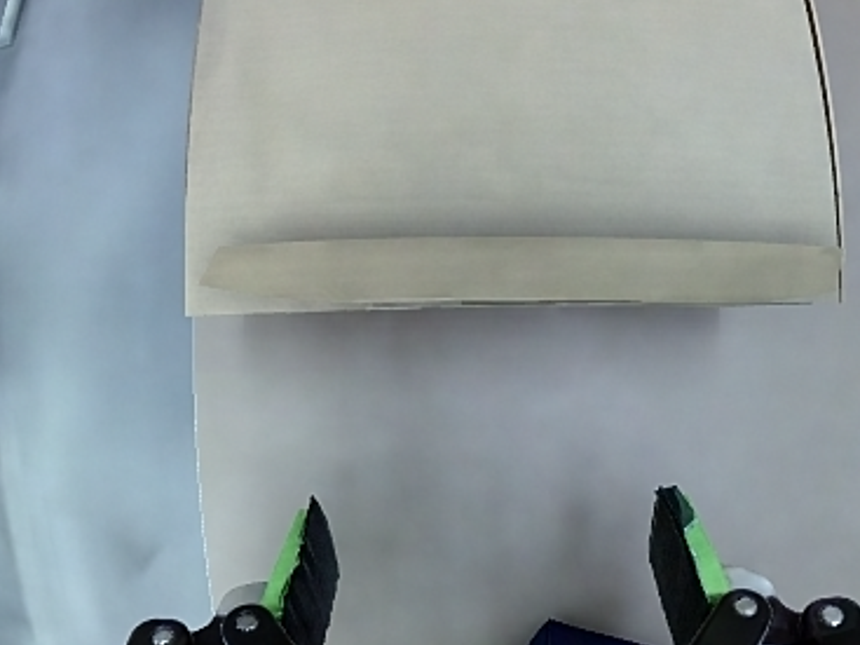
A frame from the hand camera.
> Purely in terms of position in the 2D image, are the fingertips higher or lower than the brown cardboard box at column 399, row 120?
Lower
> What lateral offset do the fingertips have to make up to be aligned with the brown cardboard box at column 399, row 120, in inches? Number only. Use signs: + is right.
-1.0
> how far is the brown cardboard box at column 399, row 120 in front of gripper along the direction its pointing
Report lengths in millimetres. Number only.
23
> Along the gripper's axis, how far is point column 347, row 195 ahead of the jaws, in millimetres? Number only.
16
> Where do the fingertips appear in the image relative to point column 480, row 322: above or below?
Below
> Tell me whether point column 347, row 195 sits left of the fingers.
Yes
